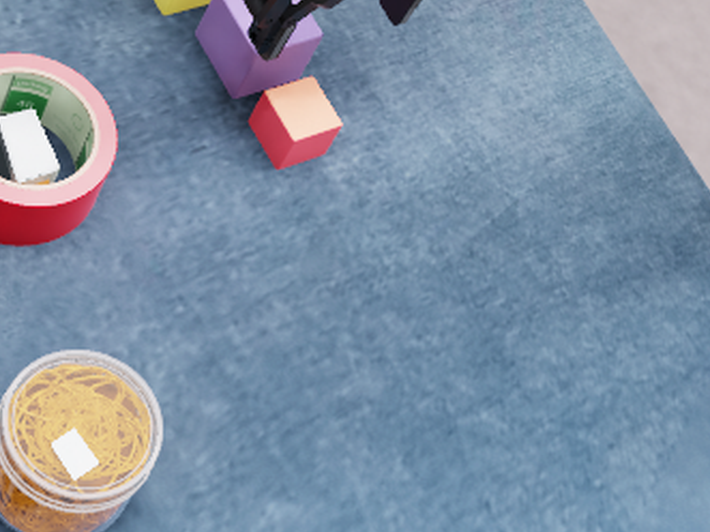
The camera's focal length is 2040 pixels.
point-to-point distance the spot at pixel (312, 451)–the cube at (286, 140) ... 0.19 m.
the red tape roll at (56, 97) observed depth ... 1.18 m.
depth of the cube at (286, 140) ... 1.23 m.
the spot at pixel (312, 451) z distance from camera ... 1.16 m.
